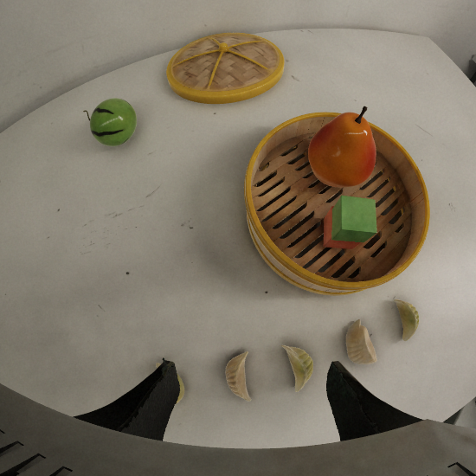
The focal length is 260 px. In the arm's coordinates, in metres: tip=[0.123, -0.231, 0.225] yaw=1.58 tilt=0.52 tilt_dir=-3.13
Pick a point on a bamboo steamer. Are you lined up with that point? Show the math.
Bamboo steamer: at (386, 266)
Going straight down, the gripper lands at: (254, 343)
Gap right in the picture ≈ 0.154 m
Gap up in the picture ≈ 0.083 m
Picture right, in the arm's axes = (cos(yaw), sin(yaw)) = (cos(1.58), sin(1.58)) = (-0.009, 1.000)
Picture up, in the arm's axes = (-sin(yaw), cos(yaw)) = (-1.000, -0.009)
Move = gap right × picture right + gap up × picture up = 0.154 × (-0.009, 1.000) + 0.083 × (-1.000, -0.009) = (-0.084, 0.153) m
New position = tip + move = (0.123, -0.231) + (-0.084, 0.153) = (0.039, -0.078) m
Length of the move = √((-0.084)² + 0.153²) = 0.175 m
Lined up (within 0.02 m)? 0.175 ≥ 0.02, so no
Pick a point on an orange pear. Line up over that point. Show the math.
Orange pear: at (332, 159)
Going straight down, the gripper lands at: (254, 343)
Gap right in the picture ≈ 0.082 m
Gap up in the picture ≈ 0.185 m
Picture right, in the arm's axes = (cos(yaw), sin(yaw)) = (cos(1.58), sin(1.58)) = (-0.009, 1.000)
Picture up, in the arm's axes = (-sin(yaw), cos(yaw)) = (-1.000, -0.009)
Move = gap right × picture right + gap up × picture up = 0.082 × (-0.009, 1.000) + 0.185 × (-1.000, -0.009) = (-0.186, 0.080) m
New position = tip + move = (0.123, -0.231) + (-0.186, 0.080) = (-0.063, -0.151) m
Length of the move = √((-0.186)² + 0.080²) = 0.202 m
Already lined up (within 0.02 m)? 0.202 ≥ 0.02, so no
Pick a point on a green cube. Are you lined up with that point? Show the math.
Green cube: at (347, 227)
Going straight down, the gripper lands at: (254, 343)
Gap right in the picture ≈ 0.082 m
Gap up in the picture ≈ 0.107 m
Picture right, in the arm's axes = (cos(yaw), sin(yaw)) = (cos(1.58), sin(1.58)) = (-0.009, 1.000)
Picture up, in the arm's axes = (-sin(yaw), cos(yaw)) = (-1.000, -0.009)
Move = gap right × picture right + gap up × picture up = 0.082 × (-0.009, 1.000) + 0.107 × (-1.000, -0.009) = (-0.108, 0.081) m
New position = tip + move = (0.123, -0.231) + (-0.108, 0.081) = (0.015, -0.150) m
Length of the move = √((-0.108)² + 0.081²) = 0.135 m
Lined up (within 0.02 m)? 0.135 ≥ 0.02, so no
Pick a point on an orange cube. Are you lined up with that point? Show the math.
Orange cube: at (351, 246)
Going straight down, the gripper lands at: (254, 343)
Gap right in the picture ≈ 0.107 m
Gap up in the picture ≈ 0.105 m
Picture right, in the arm's axes = (cos(yaw), sin(yaw)) = (cos(1.58), sin(1.58)) = (-0.009, 1.000)
Picture up, in the arm's axes = (-sin(yaw), cos(yaw)) = (-1.000, -0.009)
Move = gap right × picture right + gap up × picture up = 0.107 × (-0.009, 1.000) + 0.105 × (-1.000, -0.009) = (-0.106, 0.106) m
New position = tip + move = (0.123, -0.231) + (-0.106, 0.106) = (0.017, -0.125) m
Length of the move = √((-0.106)² + 0.106²) = 0.150 m
Lined up (within 0.02 m)? 0.150 ≥ 0.02, so no
